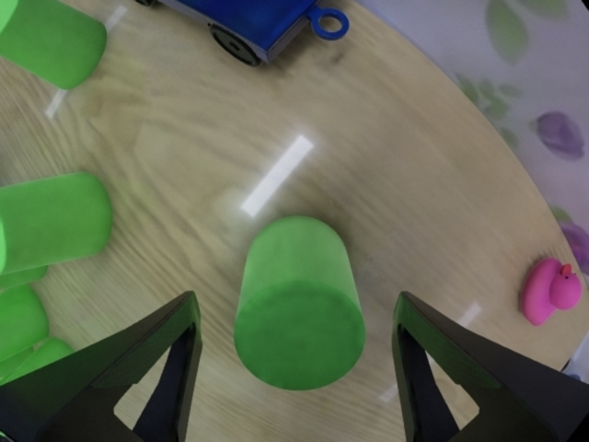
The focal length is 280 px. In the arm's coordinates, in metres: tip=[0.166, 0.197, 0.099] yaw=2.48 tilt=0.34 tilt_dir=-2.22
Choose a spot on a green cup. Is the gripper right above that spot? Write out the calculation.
Green cup: at (41, 223)
Spot straight below the gripper: (295, 259)
Error right in the picture ≈ -0.130 m
Error up in the picture ≈ 0.030 m
Picture right, in the arm's axes = (cos(yaw), sin(yaw)) = (cos(2.48), sin(2.48)) = (-0.789, 0.614)
Picture up, in the arm's axes = (-sin(yaw), cos(yaw)) = (-0.614, -0.789)
Move = error right * picture right + error up * picture up = -0.130 * (-0.789, 0.614) + 0.030 * (-0.614, -0.789) = (0.084, -0.103) m
Goal = tip + move = (0.166, 0.197) + (0.084, -0.103) = (0.250, 0.094) m
Length of the move = sqrt(0.084^2 + (-0.103)^2) = 0.133 m
Lined up (within 0.02 m)? 0.133 >= 0.02, so no
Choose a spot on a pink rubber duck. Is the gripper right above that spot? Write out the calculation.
Pink rubber duck: at (548, 275)
Spot straight below the gripper: (295, 259)
Error right in the picture ≈ 0.190 m
Error up in the picture ≈ -0.014 m
Picture right, in the arm's axes = (cos(yaw), sin(yaw)) = (cos(2.48), sin(2.48)) = (-0.789, 0.614)
Picture up, in the arm's axes = (-sin(yaw), cos(yaw)) = (-0.614, -0.789)
Move = error right * picture right + error up * picture up = 0.190 * (-0.789, 0.614) + (-0.014) * (-0.614, -0.789) = (-0.141, 0.128) m
Goal = tip + move = (0.166, 0.197) + (-0.141, 0.128) = (0.025, 0.325) m
Length of the move = sqrt((-0.141)^2 + 0.128^2) = 0.190 m
Lined up (within 0.02 m)? 0.190 >= 0.02, so no
